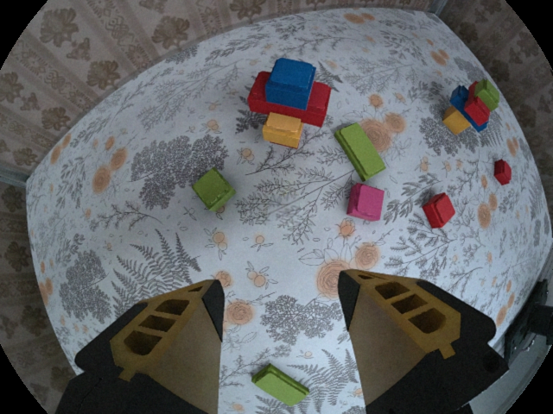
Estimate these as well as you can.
<question>Depth estimate for point (275, 185), please.
(A) 22 centimeters
(B) 32 centimeters</question>
<answer>A</answer>
<question>Would you say the small green toy brick near (214, 184) sits under 40 centimeters away from the camera?
(A) No
(B) Yes</question>
<answer>B</answer>
<question>Tell me the distance from the camera to the small blue toy brick near (292, 81).
(A) 4 centimeters
(B) 13 centimeters
(C) 22 centimeters
(D) 8 centimeters</question>
<answer>B</answer>
